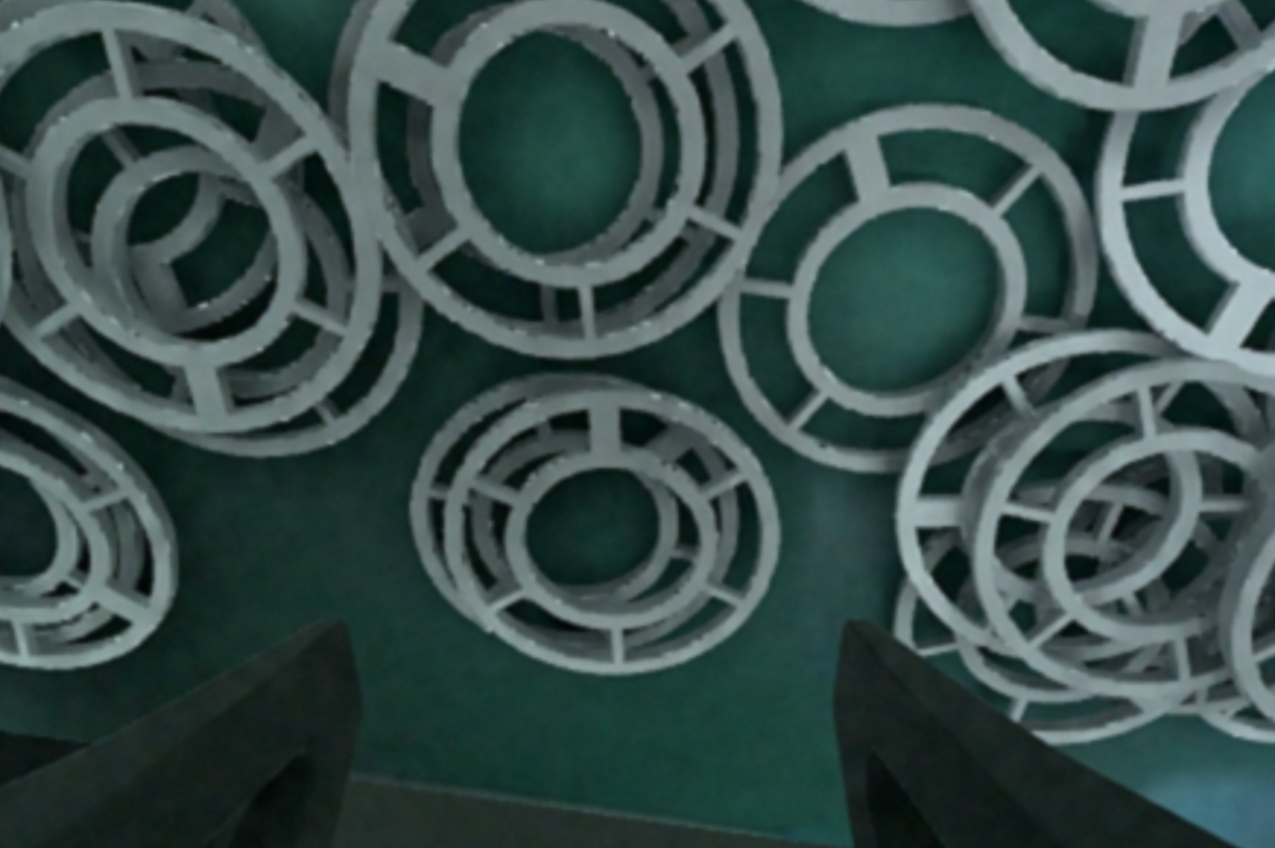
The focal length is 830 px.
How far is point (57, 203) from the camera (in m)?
0.10
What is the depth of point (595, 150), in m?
0.11
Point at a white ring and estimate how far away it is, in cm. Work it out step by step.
Pixel: (600, 404)
Opposite edges: (450, 489), (774, 570)
Span in the image = sqrt((774 - 450)^2 + (570 - 489)^2) = 334 px
Real span: about 5.2 cm
Distance from the camera = focal length * real span / span in the image = 830 * 5.2 / 334 = 12.9 cm
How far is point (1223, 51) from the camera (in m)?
0.10
